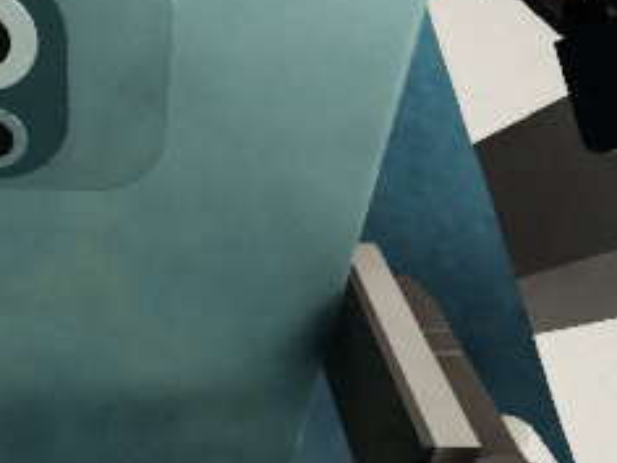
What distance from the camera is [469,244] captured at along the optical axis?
40.4cm

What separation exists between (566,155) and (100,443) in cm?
54.7

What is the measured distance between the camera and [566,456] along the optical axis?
1.262 feet

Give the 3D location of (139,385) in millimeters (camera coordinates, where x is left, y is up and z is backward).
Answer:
(30, -26, -107)

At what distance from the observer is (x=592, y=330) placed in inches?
70.47

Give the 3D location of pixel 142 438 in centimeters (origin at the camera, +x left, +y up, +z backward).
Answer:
(3.2, -3.8, -11.7)

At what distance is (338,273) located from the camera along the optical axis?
0.100 meters

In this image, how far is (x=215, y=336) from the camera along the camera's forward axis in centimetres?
10.3

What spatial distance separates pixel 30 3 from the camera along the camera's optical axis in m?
0.059

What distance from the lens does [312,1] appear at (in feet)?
0.229

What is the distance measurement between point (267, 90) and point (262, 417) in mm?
66

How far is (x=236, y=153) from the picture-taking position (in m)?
0.081

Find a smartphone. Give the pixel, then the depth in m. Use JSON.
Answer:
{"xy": [163, 103], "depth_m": 0.073}
